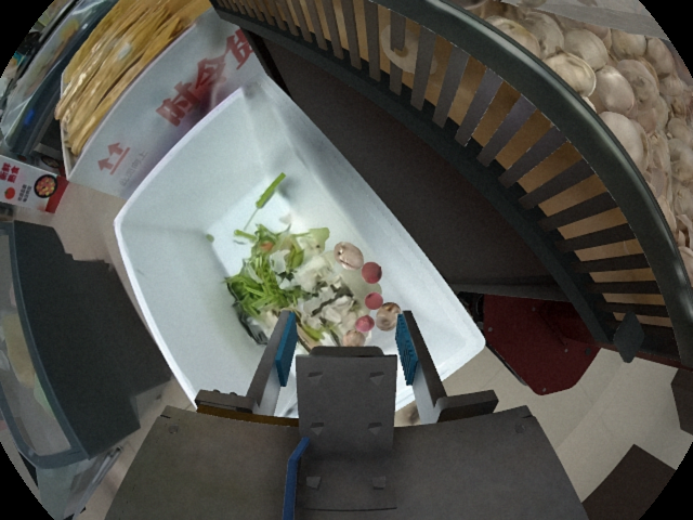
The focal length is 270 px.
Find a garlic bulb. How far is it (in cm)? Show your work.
Pixel: (386, 312)
Edge pixels: (382, 330), (393, 302)
Size in pixels = √((393 - 382)² + (330 - 302)²) = 30 px
Actual size ≈ 6.6 cm
Distance from the camera = focal length × actual size / size in pixels = 270 × 6.6 / 30 = 59.4 cm
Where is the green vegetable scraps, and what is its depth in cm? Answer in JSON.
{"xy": [263, 288], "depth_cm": 63.3}
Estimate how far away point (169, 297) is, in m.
0.469
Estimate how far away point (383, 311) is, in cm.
56.7
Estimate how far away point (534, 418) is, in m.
0.071
